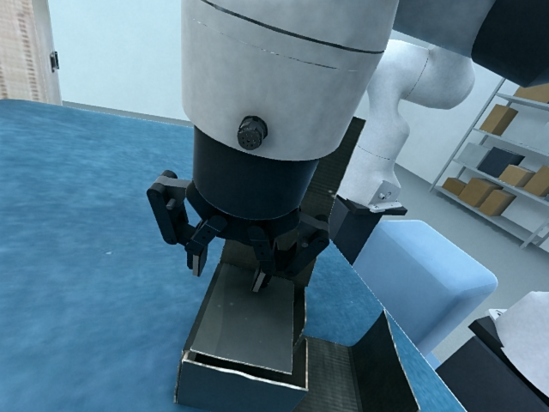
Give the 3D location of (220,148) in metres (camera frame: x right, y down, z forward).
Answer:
(-0.025, -0.027, 0.119)

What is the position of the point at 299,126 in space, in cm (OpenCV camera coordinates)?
(1.0, -3.2, 10.1)

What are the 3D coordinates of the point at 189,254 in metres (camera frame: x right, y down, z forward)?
(-0.077, 0.044, 0.228)

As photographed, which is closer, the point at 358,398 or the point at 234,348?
the point at 234,348

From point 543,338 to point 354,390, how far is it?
0.959 ft

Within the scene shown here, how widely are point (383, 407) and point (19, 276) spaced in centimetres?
42.1

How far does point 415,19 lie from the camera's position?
132 mm

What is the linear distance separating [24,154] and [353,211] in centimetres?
73.8

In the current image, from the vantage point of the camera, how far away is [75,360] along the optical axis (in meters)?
0.241

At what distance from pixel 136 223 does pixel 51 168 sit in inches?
8.99

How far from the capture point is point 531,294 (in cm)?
39.6

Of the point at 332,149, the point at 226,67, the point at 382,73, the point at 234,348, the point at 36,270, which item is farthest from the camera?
the point at 382,73

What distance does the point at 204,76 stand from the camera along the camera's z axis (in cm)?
9.6

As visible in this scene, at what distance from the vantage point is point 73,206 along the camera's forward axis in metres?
0.414

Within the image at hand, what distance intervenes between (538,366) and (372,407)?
0.278 m

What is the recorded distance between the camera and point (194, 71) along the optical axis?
99 mm

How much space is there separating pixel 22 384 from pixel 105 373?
0.060 meters

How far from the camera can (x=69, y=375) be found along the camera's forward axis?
231mm

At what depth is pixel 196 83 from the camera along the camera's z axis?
100 millimetres

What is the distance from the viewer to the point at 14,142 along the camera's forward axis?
52.3 cm

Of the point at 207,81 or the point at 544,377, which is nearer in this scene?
the point at 207,81

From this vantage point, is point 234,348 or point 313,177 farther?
point 313,177

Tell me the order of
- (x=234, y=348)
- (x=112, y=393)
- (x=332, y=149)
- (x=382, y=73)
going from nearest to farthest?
(x=332, y=149) → (x=234, y=348) → (x=112, y=393) → (x=382, y=73)
